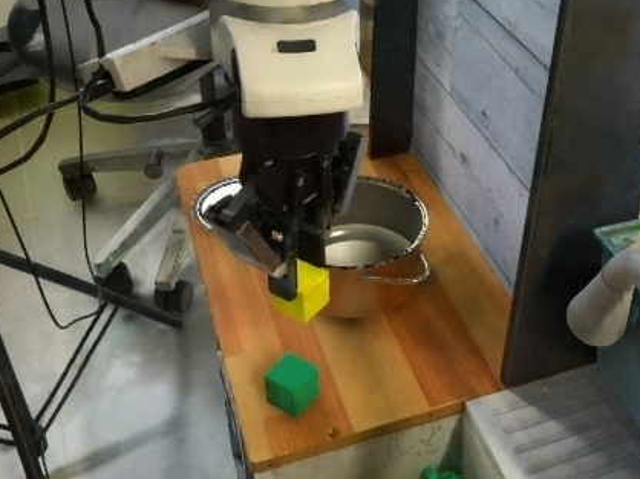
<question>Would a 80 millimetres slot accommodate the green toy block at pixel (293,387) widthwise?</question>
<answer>yep</answer>
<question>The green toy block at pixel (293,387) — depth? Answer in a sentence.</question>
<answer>It's about 627 millimetres away.</answer>
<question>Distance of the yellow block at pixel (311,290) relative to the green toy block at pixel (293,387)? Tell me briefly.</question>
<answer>Approximately 80 millimetres.</answer>
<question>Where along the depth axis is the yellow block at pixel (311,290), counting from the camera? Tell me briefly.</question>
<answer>Looks like 605 millimetres.</answer>
